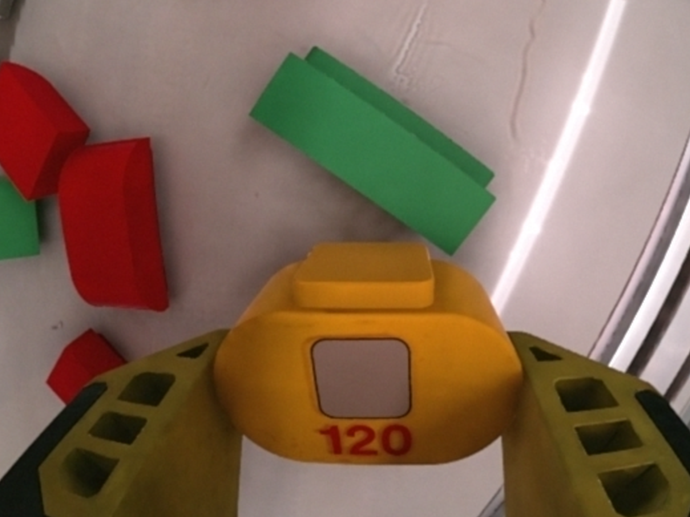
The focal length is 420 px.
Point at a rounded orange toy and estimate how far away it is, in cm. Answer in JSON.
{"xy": [327, 326], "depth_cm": 7.4}
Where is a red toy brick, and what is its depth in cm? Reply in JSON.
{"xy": [25, 120], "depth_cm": 10.3}
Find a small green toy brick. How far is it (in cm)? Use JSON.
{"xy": [7, 225], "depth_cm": 11.6}
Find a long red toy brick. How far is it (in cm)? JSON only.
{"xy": [108, 231], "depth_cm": 11.5}
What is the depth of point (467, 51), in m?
0.123
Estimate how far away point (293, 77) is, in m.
0.095
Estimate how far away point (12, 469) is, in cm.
4.2
